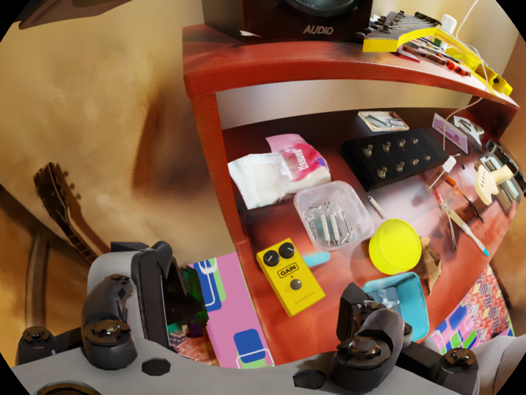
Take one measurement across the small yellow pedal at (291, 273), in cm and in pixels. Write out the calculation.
Real span ≈ 6.0 cm
Opposite edges: (271, 286), (307, 265)
Span in pixels = √((307 - 271)² + (286 - 265)²) = 42 px
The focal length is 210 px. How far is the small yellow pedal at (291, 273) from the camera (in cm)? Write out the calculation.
Distance from the camera = focal length · real span / span in pixels = 210 · 6.0 / 42 = 30.0 cm
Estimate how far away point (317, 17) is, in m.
0.160
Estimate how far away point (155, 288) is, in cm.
7.7
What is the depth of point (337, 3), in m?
0.145
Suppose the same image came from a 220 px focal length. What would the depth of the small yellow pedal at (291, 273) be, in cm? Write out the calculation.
Distance from the camera = focal length · real span / span in pixels = 220 · 6.0 / 42 = 31.4 cm
